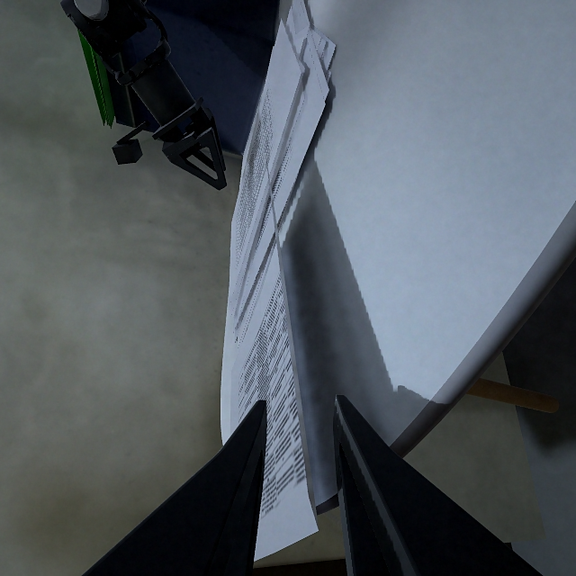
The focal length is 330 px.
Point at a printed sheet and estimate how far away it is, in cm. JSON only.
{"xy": [241, 232], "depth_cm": 47.9}
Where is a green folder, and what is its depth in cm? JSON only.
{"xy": [91, 69], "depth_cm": 52.9}
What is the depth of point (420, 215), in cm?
12.1
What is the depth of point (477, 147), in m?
0.100
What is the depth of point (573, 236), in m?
0.073
